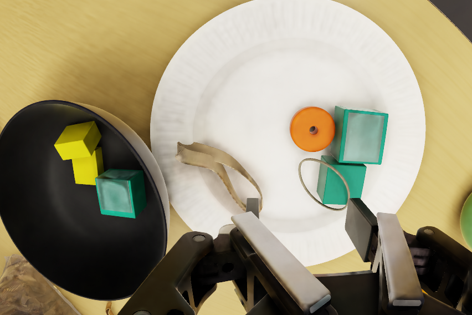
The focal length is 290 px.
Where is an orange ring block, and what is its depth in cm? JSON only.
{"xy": [303, 123], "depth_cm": 21.4}
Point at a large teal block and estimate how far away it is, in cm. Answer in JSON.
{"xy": [348, 141], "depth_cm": 20.2}
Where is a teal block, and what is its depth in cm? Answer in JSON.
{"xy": [114, 191], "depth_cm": 21.1}
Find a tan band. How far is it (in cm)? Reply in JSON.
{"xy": [208, 155], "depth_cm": 22.1}
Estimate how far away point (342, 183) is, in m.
0.214
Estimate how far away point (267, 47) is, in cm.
20.1
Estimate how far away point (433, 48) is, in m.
0.203
